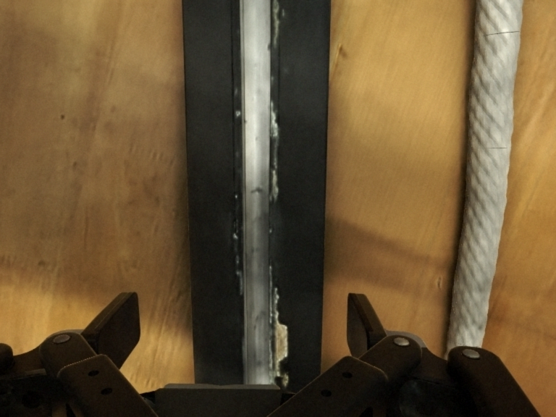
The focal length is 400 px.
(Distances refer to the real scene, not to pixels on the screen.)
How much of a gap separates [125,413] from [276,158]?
0.132 meters

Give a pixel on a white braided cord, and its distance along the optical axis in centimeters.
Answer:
(481, 199), 19.9 centimeters

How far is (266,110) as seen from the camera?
20.2 centimetres

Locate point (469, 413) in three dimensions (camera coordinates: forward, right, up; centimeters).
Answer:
(11.0, 5.2, -5.6)

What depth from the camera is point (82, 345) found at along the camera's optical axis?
118mm

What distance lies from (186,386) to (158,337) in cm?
13.9

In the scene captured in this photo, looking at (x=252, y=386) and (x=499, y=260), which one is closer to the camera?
(x=252, y=386)

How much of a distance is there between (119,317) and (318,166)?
108 mm

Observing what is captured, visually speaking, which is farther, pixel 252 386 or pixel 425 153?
pixel 425 153

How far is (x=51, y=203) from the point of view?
21.9 cm

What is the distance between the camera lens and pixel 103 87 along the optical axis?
0.679 feet

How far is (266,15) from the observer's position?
0.637 ft

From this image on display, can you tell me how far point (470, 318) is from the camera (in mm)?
210

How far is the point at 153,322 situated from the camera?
23.1 centimetres

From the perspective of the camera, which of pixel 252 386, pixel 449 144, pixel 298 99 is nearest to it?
pixel 252 386

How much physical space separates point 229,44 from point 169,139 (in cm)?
5.9

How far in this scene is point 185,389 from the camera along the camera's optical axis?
10.2 cm

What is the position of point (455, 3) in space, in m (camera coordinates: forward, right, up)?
(0.197, 0.086, 0.100)
